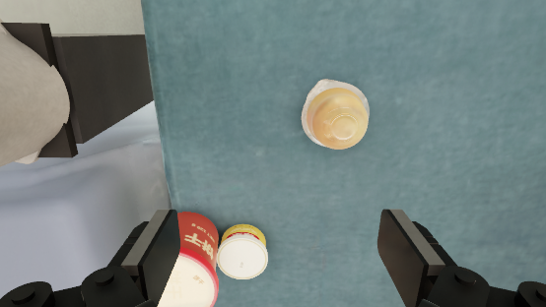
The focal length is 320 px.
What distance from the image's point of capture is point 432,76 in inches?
16.26

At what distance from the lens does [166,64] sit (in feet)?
1.316

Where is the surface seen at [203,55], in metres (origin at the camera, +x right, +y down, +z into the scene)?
(-0.087, -0.123, 0.398)

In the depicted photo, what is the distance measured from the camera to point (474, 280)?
0.086 m

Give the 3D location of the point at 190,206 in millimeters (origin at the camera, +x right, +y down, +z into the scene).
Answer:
(-125, 80, 476)

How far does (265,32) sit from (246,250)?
29.9 centimetres

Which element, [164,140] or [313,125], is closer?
[313,125]

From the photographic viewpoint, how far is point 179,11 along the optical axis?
1.245 feet

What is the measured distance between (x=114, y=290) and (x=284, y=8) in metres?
0.368

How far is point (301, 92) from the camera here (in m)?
0.417

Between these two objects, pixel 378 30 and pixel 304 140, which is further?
pixel 304 140

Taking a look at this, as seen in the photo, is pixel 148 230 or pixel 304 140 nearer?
pixel 148 230

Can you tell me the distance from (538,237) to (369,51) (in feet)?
1.360

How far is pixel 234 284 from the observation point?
0.532 m

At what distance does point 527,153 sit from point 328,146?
297mm

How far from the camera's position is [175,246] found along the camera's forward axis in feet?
0.424

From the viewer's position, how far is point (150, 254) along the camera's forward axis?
3.99 inches
